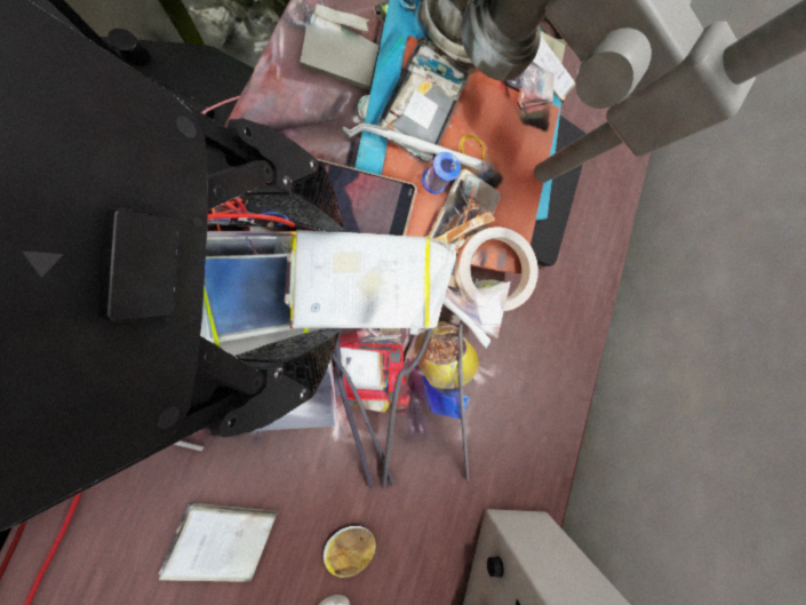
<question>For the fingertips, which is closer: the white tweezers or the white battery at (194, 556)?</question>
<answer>the white tweezers</answer>
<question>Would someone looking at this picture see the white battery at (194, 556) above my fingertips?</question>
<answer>no</answer>
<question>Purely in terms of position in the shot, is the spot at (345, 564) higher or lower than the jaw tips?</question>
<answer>lower</answer>
